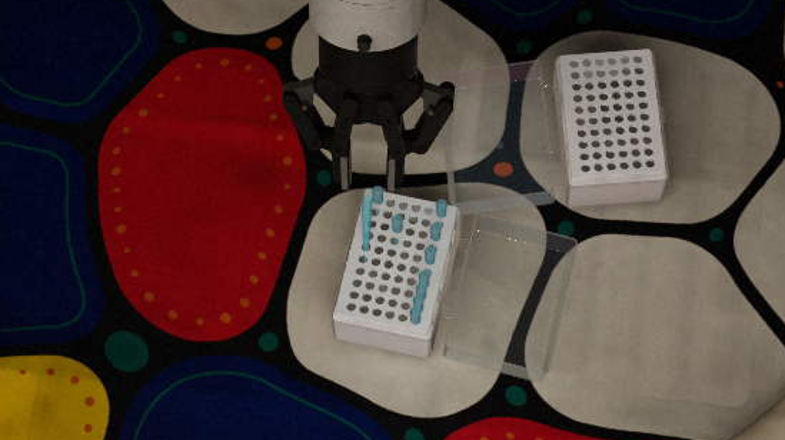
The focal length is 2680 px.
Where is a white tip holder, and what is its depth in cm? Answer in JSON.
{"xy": [595, 119], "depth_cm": 226.3}
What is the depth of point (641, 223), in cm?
223.1
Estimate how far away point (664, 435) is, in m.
2.163
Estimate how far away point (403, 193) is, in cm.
224.6
